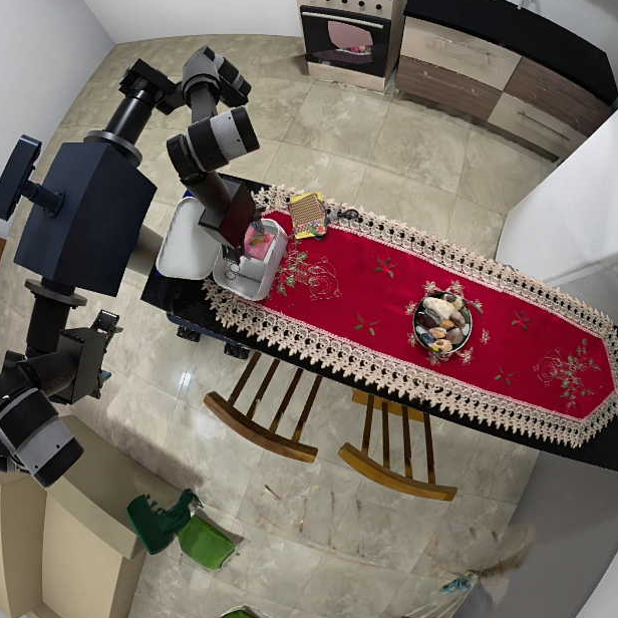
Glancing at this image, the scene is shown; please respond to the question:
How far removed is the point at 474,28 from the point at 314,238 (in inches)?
63.40

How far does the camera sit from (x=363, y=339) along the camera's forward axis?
743mm

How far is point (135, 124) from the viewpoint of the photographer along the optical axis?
63.7cm

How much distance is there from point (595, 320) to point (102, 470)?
2408 mm

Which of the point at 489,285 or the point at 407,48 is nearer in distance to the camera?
the point at 489,285

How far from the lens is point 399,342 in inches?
28.95

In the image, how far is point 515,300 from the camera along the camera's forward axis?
2.354 ft

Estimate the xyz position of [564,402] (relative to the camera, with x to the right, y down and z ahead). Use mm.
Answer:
(676, 250, 669)

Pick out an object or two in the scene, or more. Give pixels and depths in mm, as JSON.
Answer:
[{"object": "flowered basket-shaped card", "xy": [309, 208], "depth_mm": 788}, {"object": "red lace table runner", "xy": [571, 378], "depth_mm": 674}, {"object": "wooden chair", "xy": [214, 401], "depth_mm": 916}, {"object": "white bowl", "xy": [418, 308], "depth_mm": 734}]

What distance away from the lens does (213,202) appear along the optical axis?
44.7 centimetres

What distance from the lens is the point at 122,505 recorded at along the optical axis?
136.4 centimetres

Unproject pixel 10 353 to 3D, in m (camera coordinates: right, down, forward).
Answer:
(-0.686, 0.104, 0.536)

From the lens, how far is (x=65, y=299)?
574 millimetres

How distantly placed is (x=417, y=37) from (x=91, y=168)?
1.852 m

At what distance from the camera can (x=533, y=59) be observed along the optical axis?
1118mm

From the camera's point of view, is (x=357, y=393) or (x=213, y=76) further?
(x=357, y=393)

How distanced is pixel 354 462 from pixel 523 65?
2112mm

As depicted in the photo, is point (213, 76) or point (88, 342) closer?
point (88, 342)
